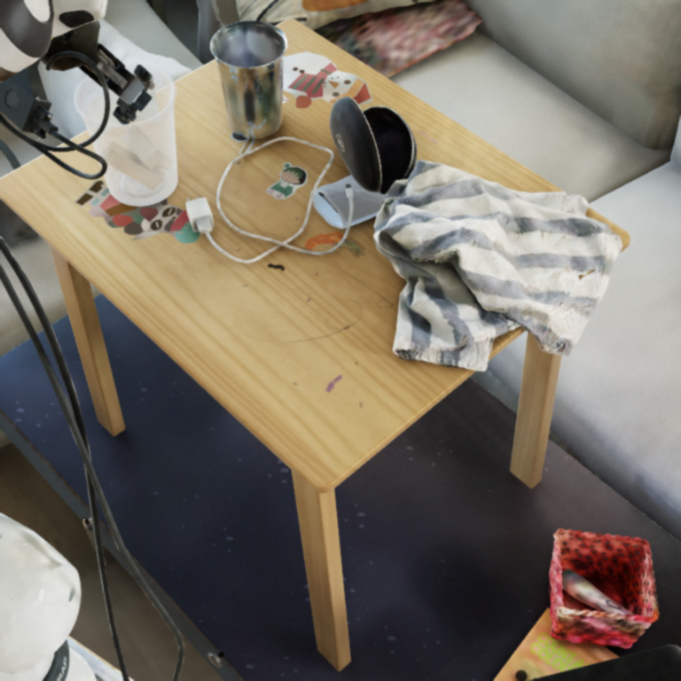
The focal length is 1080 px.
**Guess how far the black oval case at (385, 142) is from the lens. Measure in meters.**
1.35

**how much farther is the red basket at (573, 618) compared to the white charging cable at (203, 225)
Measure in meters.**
0.19

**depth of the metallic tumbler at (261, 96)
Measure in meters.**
1.33

